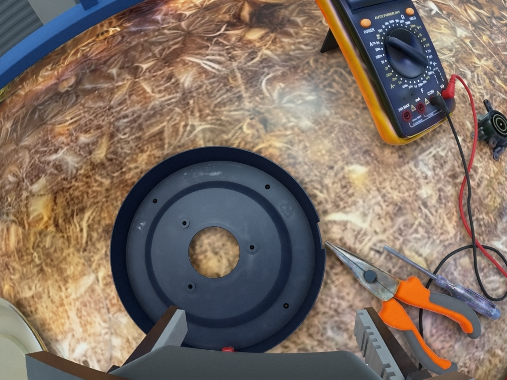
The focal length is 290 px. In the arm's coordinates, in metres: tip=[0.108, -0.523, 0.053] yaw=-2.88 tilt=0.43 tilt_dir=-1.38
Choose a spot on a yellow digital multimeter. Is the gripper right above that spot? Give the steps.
Yellow digital multimeter: pixel (367, 25)
Spot straight below the gripper: (269, 304)
Error right in the image ≈ 0.072 m
Error up in the image ≈ 0.194 m
Image right, in the arm's axes = (cos(yaw), sin(yaw)) = (cos(-2.88), sin(-2.88)) = (-0.966, -0.259)
Image up, in the arm's axes = (-sin(yaw), cos(yaw)) = (0.259, -0.966)
Move = error right × image right + error up × image up = 0.072 × (-0.966, -0.259) + 0.194 × (0.259, -0.966) = (-0.019, -0.206) m
New position = tip + move = (0.108, -0.523) + (-0.019, -0.206) = (0.089, -0.729) m
Length of the move = √((-0.019)² + (-0.206)²) = 0.207 m
Lined up (within 0.02 m)? 0.207 ≥ 0.02, so no
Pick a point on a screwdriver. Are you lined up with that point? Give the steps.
Screwdriver: pixel (490, 312)
Spot straight below the gripper: (269, 304)
Error right in the image ≈ 0.187 m
Error up in the image ≈ -0.028 m
Image right, in the arm's axes = (cos(yaw), sin(yaw)) = (cos(-2.88), sin(-2.88)) = (-0.966, -0.259)
Image up, in the arm's axes = (-sin(yaw), cos(yaw)) = (0.259, -0.966)
Move = error right × image right + error up × image up = 0.187 × (-0.966, -0.259) + (-0.028) × (0.259, -0.966) = (-0.188, -0.021) m
New position = tip + move = (0.108, -0.523) + (-0.188, -0.021) = (-0.080, -0.544) m
Length of the move = √((-0.188)² + (-0.021)²) = 0.189 m
Lined up (within 0.02 m)? 0.189 ≥ 0.02, so no
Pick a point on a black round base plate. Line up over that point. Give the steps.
Black round base plate: pixel (211, 183)
Spot straight below the gripper: (269, 304)
Error right in the image ≈ -0.047 m
Error up in the image ≈ 0.089 m
Image right, in the arm's axes = (cos(yaw), sin(yaw)) = (cos(-2.88), sin(-2.88)) = (-0.966, -0.259)
Image up, in the arm's axes = (-sin(yaw), cos(yaw)) = (0.259, -0.966)
Move = error right × image right + error up × image up = -0.047 × (-0.966, -0.259) + 0.089 × (0.259, -0.966) = (0.068, -0.074) m
New position = tip + move = (0.108, -0.523) + (0.068, -0.074) = (0.176, -0.597) m
Length of the move = √(0.068² + (-0.074)²) = 0.100 m
Lined up before moving (within 0.02 m)? 0.100 ≥ 0.02, so no
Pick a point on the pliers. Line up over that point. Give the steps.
Pliers: pixel (405, 294)
Spot straight below the gripper: (269, 304)
Error right in the image ≈ 0.098 m
Error up in the image ≈ 0.002 m
Image right, in the arm's axes = (cos(yaw), sin(yaw)) = (cos(-2.88), sin(-2.88)) = (-0.966, -0.259)
Image up, in the arm's axes = (-sin(yaw), cos(yaw)) = (0.259, -0.966)
Move = error right × image right + error up × image up = 0.098 × (-0.966, -0.259) + 0.002 × (0.259, -0.966) = (-0.094, -0.027) m
New position = tip + move = (0.108, -0.523) + (-0.094, -0.027) = (0.014, -0.550) m
Length of the move = √((-0.094)² + (-0.027)²) = 0.098 m
Lined up before moving (within 0.02 m)? 0.098 ≥ 0.02, so no
